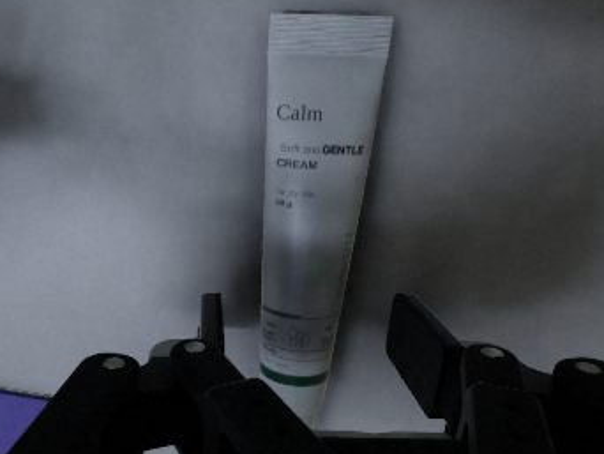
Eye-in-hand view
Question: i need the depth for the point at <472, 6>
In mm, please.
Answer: 168 mm.

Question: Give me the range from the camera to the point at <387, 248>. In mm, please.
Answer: Maybe 182 mm.

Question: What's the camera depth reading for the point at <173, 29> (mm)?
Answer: 153 mm or so.

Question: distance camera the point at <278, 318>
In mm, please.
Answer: It's roughly 162 mm from the lens.

